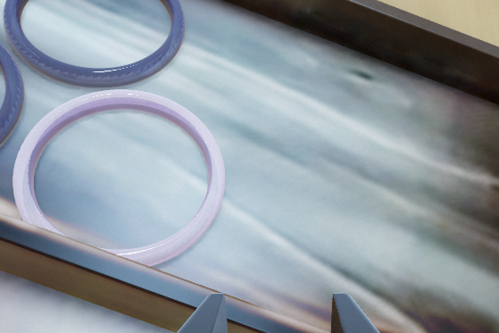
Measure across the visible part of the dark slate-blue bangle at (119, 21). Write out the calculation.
Actual span ≈ 6.7 cm
Opposite edges: (3, 21), (184, 21)
Span in pixels = 184 - 3 = 181 px
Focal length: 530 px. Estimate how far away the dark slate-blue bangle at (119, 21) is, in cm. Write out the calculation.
Distance = focal length * actual span / span in pixels = 530 * 6.7 / 181 = 19.6 cm
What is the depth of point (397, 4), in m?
0.28
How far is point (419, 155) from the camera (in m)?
0.22
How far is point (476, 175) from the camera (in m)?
0.22
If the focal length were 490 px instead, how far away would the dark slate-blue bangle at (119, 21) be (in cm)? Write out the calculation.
Distance = focal length * actual span / span in pixels = 490 * 6.7 / 181 = 18.1 cm
